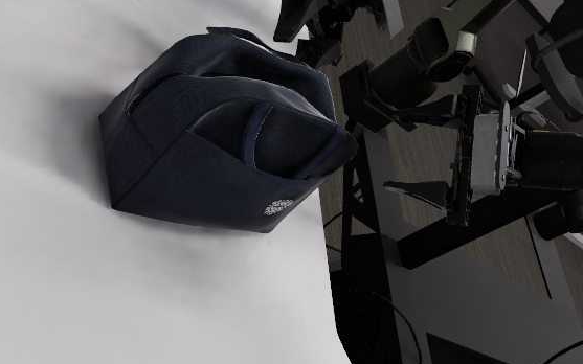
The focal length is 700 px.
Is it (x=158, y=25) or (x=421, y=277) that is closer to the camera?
(x=158, y=25)

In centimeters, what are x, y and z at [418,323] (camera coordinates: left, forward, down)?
(-19.2, 104.4, 21.5)

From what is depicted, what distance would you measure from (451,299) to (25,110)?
75.9cm

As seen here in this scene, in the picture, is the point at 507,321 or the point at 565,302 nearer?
the point at 507,321

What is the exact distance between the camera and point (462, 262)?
125.1cm

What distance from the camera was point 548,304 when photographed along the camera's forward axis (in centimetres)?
145.7

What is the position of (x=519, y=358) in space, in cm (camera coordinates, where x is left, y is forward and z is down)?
(-41.1, 124.0, 31.8)

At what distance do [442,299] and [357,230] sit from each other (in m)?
1.326

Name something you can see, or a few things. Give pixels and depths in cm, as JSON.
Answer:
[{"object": "dark blue lunch bag", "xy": [219, 89], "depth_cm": 62.9}]

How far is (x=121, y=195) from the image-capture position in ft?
2.239

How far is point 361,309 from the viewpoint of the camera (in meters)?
1.085

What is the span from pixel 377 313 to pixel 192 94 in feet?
1.838

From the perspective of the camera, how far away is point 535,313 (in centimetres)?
138.5

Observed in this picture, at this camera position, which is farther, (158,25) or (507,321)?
(507,321)

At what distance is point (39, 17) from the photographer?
2.454 feet

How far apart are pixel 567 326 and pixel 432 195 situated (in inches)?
37.32

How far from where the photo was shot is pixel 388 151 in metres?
1.242

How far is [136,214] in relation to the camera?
711mm
